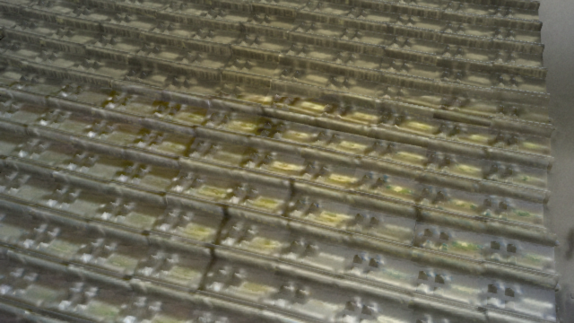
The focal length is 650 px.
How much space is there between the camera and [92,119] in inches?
7.40

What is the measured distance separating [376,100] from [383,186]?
3.1 centimetres

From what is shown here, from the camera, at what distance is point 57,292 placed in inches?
5.80

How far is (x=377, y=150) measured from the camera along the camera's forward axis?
178mm

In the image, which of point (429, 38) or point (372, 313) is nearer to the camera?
point (372, 313)

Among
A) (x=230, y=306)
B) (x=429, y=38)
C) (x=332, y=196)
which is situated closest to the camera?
(x=230, y=306)

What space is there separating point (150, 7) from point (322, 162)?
0.301 ft

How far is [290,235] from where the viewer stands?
0.158 meters

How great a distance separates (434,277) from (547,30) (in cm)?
11.4

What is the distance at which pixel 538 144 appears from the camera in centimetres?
17.9

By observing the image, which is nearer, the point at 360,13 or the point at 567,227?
the point at 567,227

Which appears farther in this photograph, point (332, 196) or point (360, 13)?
point (360, 13)

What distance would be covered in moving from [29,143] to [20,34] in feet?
0.173

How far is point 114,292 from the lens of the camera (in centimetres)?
14.7

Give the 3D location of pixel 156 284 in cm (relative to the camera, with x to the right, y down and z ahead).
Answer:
(-2.9, 2.8, 14.5)

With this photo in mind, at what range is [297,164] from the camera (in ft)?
0.573

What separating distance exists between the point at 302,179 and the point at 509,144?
59 millimetres

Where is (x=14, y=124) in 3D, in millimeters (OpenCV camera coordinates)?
(-77, -10, 183)

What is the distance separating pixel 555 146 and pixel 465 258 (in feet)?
0.173

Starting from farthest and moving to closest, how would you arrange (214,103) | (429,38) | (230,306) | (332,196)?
(429,38) > (214,103) > (332,196) > (230,306)

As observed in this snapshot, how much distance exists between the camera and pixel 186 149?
17.9 cm

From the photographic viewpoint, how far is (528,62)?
205 mm

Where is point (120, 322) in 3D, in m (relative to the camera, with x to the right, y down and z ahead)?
(-0.036, 0.035, 0.142)
